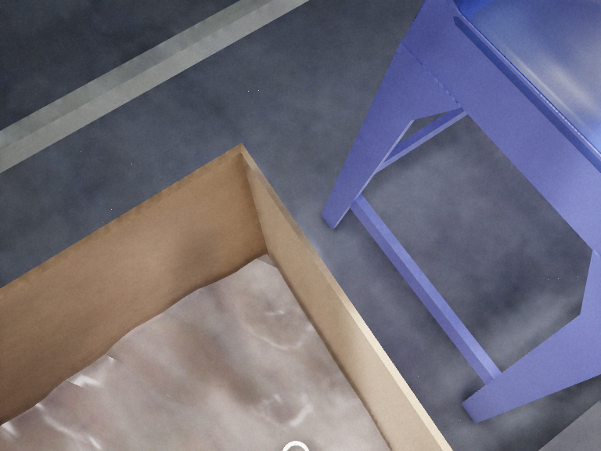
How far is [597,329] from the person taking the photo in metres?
0.39

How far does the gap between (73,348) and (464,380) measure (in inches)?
21.14

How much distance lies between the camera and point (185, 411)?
457mm

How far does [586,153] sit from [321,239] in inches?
20.17

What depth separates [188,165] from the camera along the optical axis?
0.85 meters

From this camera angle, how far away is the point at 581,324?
40.2 cm

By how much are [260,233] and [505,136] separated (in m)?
0.22

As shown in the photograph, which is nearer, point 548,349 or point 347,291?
point 548,349

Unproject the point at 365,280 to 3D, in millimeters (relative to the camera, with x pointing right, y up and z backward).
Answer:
(98, -84, -778)

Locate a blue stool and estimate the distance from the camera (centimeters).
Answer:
[553, 130], 32.9 centimeters

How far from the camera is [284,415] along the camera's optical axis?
0.47m

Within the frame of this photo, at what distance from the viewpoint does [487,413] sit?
0.66m

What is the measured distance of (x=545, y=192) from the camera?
36.4 centimetres

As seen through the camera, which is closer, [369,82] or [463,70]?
[463,70]

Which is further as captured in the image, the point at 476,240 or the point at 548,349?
the point at 476,240

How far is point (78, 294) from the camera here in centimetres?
33.9

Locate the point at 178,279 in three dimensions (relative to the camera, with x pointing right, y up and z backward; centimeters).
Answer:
(-10.2, -4.5, -42.6)

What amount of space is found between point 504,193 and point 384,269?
9.21 inches
